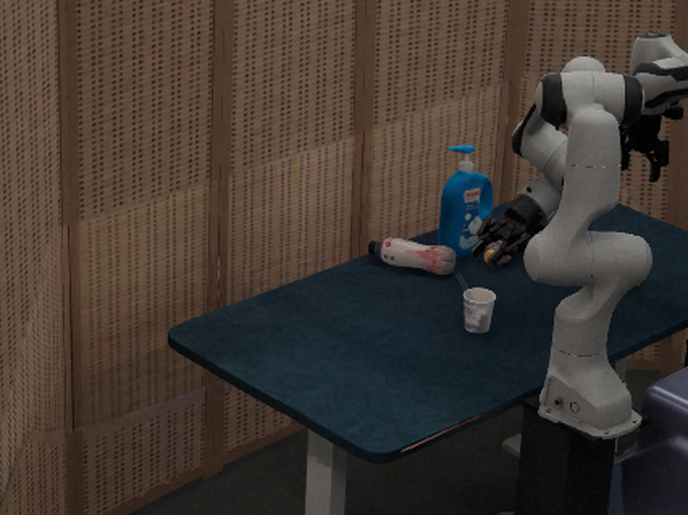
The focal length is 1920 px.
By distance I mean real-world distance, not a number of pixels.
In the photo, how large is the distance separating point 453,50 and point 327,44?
17.31 inches

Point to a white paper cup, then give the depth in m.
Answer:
(478, 315), 4.296 m

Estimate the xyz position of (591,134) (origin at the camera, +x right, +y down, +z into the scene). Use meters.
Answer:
(0.488, -0.242, 3.798)

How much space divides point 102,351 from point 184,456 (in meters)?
0.50

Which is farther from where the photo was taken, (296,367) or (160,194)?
(160,194)

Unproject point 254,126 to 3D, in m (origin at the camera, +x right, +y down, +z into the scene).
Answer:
(-0.223, -0.325, 4.774)

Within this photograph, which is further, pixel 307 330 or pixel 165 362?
pixel 165 362

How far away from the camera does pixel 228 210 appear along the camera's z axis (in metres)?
4.80

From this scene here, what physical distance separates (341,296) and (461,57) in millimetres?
1007

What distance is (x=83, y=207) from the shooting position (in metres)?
4.41

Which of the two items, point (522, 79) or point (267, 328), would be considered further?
point (522, 79)

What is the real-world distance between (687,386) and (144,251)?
135.3cm

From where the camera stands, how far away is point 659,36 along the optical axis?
426.0 centimetres

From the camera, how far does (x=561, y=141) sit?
4262 millimetres

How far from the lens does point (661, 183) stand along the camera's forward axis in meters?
5.46

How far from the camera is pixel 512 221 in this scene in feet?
14.16

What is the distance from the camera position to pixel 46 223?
168.08 inches

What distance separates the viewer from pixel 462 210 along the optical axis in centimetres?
462.5
